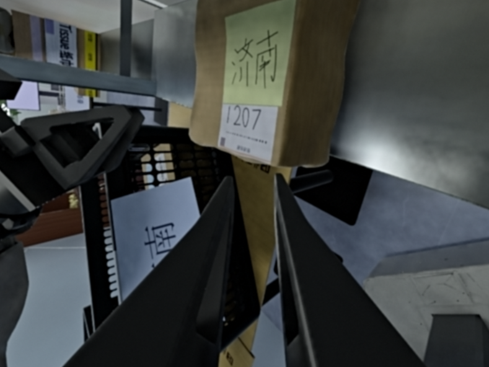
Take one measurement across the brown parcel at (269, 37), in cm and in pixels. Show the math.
True size ≈ 15.4 cm
Opposite edges: (194, 31), (347, 44)
Size in pixels = √((347 - 194)² + (44 - 31)²) = 154 px
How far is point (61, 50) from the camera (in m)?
0.91
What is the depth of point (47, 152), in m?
0.19
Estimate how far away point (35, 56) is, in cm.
88.0
